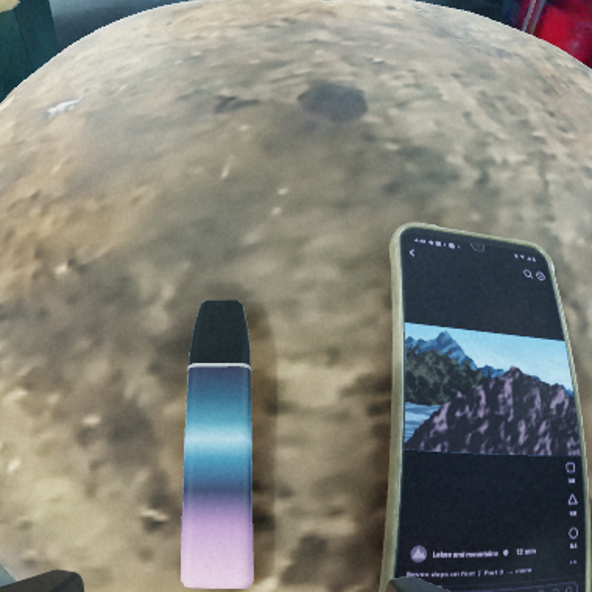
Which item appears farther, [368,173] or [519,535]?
[368,173]

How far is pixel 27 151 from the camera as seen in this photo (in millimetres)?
221

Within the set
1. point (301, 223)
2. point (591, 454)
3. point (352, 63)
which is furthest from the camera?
point (352, 63)

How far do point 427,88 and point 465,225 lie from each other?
0.124m

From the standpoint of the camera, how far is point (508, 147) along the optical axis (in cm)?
25.2

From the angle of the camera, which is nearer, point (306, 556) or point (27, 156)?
point (306, 556)

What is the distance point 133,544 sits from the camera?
4.85 inches

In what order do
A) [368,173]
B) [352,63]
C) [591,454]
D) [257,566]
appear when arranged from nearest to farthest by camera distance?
[257,566]
[591,454]
[368,173]
[352,63]

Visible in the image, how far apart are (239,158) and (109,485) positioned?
159mm

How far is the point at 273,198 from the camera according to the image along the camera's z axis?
0.677ft

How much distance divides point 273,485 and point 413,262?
99 mm

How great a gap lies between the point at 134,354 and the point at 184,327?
0.070ft

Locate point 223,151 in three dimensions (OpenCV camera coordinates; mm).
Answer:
(-36, -72, 221)

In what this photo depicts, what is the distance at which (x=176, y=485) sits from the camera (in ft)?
0.446

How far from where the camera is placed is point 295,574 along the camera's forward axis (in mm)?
122

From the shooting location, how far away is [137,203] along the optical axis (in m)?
0.201

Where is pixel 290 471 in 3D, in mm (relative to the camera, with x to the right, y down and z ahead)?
(-1, 56, 142)

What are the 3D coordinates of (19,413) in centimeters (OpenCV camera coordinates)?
(-9.9, 4.3, 14.2)

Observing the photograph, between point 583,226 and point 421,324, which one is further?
point 583,226

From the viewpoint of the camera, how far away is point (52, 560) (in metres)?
0.116

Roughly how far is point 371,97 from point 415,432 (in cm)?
20.2

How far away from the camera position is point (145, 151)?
22.1 cm
